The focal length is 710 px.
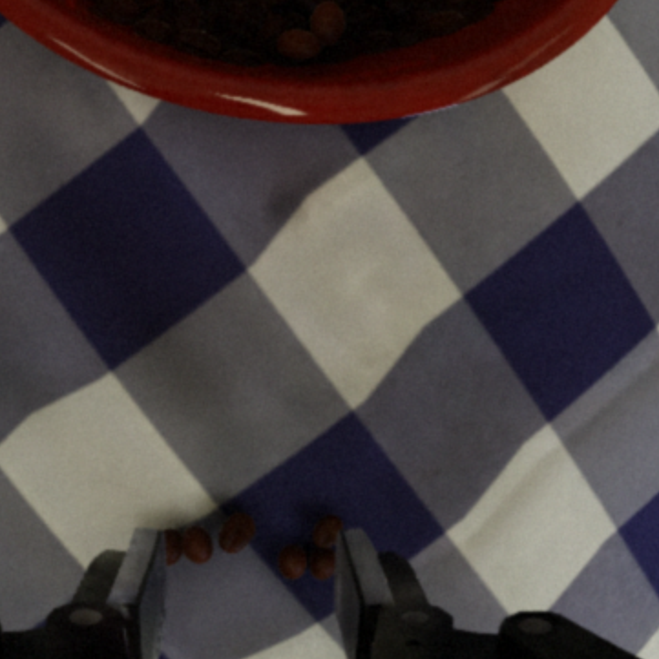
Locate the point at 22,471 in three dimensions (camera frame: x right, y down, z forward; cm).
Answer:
(-7.6, 3.8, 16.7)

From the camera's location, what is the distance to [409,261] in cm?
17.4

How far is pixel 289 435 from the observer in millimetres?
175

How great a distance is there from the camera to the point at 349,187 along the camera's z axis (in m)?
0.170

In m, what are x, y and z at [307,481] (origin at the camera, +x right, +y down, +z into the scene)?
(-0.005, 0.038, 0.177)

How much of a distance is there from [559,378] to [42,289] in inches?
5.24

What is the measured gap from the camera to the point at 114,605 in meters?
0.111

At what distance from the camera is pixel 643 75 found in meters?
0.177

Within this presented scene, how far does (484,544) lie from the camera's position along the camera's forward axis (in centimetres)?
18.6

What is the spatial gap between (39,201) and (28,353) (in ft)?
0.123

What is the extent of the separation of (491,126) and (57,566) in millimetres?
159

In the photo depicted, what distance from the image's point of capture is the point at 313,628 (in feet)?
0.599

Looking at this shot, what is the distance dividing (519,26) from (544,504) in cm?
12.5

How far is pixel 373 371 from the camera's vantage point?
0.176m

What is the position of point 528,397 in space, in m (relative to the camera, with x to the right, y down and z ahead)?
(0.052, 0.019, 0.183)

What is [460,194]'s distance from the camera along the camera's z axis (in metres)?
0.174

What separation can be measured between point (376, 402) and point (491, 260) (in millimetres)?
45

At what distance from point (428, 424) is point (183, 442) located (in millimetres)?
61
